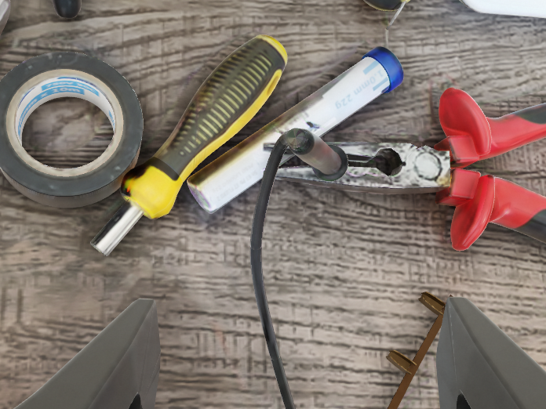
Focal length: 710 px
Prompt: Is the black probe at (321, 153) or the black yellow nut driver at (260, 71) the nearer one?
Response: The black probe

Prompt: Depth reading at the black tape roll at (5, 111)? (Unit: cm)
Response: 22.8 cm

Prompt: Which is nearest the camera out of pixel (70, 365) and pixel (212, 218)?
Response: Pixel (70, 365)

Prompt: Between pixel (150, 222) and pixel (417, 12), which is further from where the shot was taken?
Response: Pixel (417, 12)

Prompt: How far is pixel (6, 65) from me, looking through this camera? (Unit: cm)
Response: 25.0 cm

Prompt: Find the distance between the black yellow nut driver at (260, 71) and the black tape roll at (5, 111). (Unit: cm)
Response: 8.5 cm

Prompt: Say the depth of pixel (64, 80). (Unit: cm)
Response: 23.8 cm

